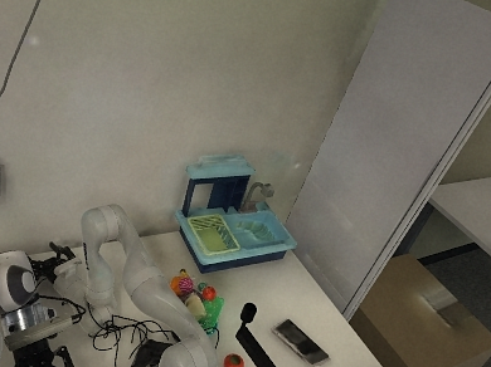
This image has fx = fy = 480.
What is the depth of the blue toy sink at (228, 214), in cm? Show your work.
Real size ≈ 43.6 cm
Edge pixels: (204, 156), (249, 264)
Size in the image = √((249 − 204)² + (264 − 156)²) = 117 px
Distance from the camera = focal length × real size ÷ size in the image = 480 × 43.6 ÷ 117 = 178.9 cm
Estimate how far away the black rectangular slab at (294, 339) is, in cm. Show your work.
Real size ≈ 17.7 cm
Edge pixels: (278, 324), (322, 364)
Size in the image = √((322 − 278)² + (364 − 324)²) = 59 px
Distance from the camera = focal length × real size ÷ size in the image = 480 × 17.7 ÷ 59 = 144.0 cm
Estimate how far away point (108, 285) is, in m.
1.31
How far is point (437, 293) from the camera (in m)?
2.27
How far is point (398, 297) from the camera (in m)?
2.17
